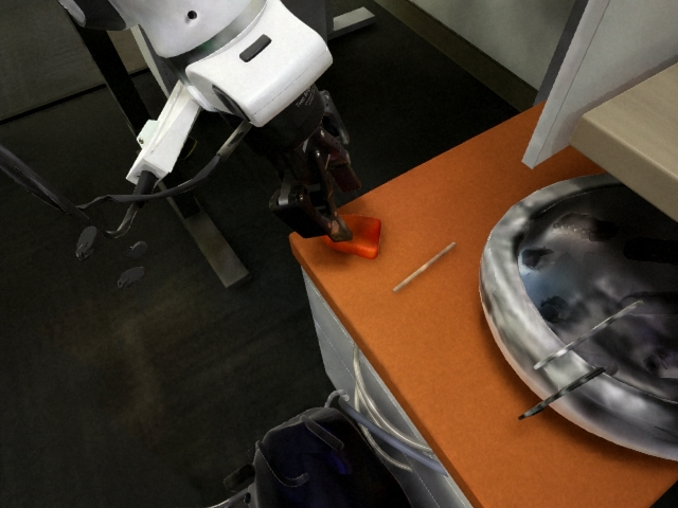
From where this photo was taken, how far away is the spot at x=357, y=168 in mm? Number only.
1272
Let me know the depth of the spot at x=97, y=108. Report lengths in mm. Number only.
1487
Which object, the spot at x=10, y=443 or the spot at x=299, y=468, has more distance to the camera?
spot at x=10, y=443
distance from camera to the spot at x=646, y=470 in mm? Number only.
335
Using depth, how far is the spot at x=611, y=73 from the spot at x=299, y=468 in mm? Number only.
487
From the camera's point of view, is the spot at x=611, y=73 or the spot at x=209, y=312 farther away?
spot at x=209, y=312
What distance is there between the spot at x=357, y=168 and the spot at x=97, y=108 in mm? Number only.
969
